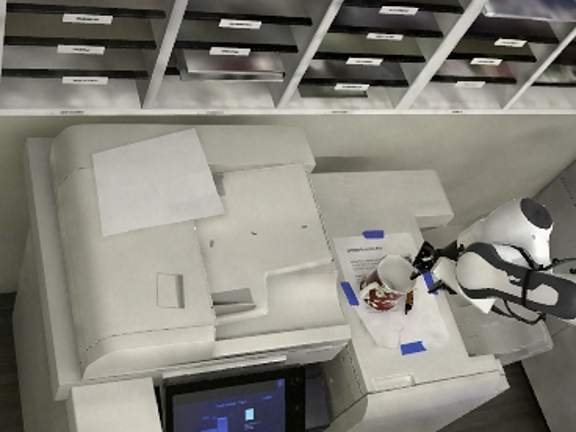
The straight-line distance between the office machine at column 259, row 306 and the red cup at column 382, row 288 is thirty-one centimetres.
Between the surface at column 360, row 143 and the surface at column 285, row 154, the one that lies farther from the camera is the surface at column 360, row 143.
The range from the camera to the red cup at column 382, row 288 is one hundred sixty-eight centimetres.
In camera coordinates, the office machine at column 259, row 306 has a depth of one hundred fifty centimetres.
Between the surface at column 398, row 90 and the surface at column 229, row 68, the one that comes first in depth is the surface at column 229, row 68.
